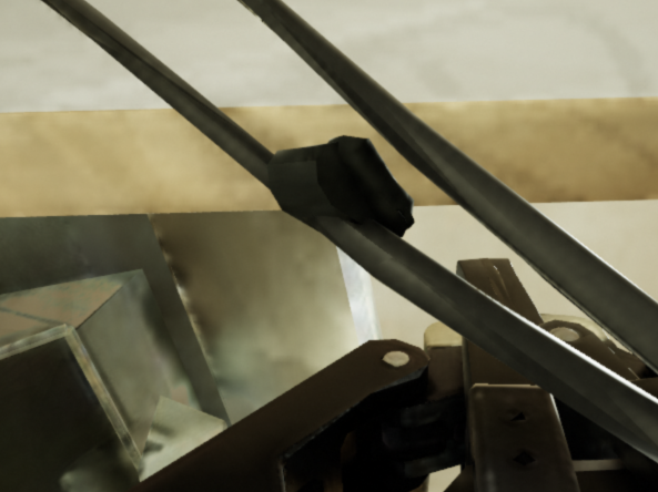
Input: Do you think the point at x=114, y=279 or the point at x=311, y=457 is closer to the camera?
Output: the point at x=311, y=457
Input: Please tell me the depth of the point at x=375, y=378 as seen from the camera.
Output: 11.2cm
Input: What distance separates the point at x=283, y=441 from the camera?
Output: 9.8cm
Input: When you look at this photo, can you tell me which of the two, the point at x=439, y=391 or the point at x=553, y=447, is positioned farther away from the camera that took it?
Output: the point at x=439, y=391
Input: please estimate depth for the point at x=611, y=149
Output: 11.2cm
